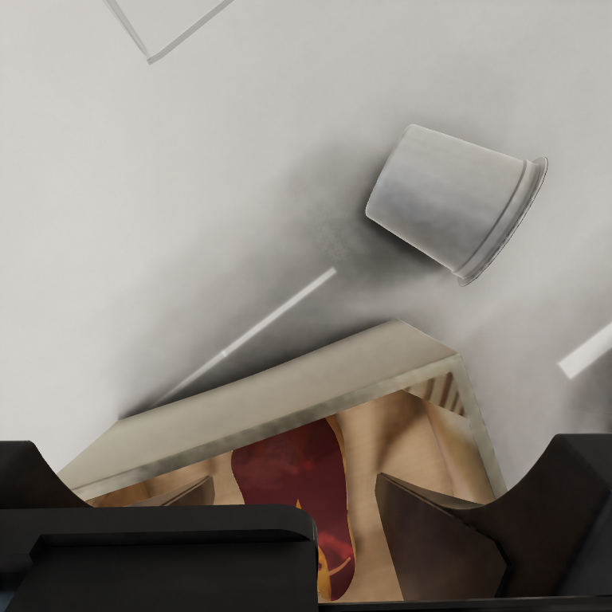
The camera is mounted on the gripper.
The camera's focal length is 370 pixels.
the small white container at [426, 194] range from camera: 0.12 m
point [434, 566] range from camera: 0.10 m
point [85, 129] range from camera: 0.16 m
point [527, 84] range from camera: 0.16 m
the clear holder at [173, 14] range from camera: 0.14 m
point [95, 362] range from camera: 0.16 m
